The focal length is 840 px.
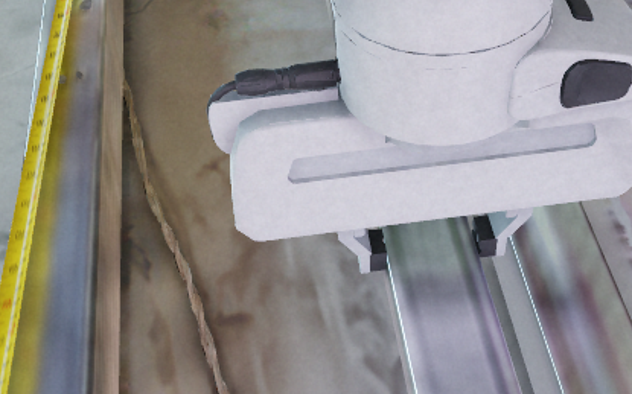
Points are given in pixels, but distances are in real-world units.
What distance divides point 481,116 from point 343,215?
0.10 m

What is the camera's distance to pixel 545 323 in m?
0.43

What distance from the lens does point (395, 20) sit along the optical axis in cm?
31.3

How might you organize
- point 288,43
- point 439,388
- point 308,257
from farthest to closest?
point 288,43 → point 308,257 → point 439,388

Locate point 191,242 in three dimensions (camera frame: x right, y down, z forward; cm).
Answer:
(-8.4, 3.1, 56.6)

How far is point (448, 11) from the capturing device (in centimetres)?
30.5

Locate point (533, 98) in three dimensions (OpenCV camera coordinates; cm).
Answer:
(8.8, -4.0, 34.1)

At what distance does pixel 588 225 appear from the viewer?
47.9 centimetres

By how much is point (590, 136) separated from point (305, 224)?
14.0 centimetres

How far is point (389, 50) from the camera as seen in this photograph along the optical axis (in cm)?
32.2

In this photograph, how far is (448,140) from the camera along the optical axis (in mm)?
345

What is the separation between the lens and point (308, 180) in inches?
15.37

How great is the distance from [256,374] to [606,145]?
0.23m

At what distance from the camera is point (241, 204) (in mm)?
396

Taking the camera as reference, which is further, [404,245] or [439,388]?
[404,245]

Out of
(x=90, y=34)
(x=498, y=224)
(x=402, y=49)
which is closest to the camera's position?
(x=402, y=49)

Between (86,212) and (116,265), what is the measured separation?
4.1 cm

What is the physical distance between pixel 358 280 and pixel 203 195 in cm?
13.6

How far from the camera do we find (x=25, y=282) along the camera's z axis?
1.530ft

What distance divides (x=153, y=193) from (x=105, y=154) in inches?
2.15

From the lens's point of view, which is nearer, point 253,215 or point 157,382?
point 253,215

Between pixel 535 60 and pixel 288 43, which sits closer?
pixel 535 60

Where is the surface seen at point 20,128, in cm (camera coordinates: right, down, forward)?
(-23.1, -5.3, 66.5)
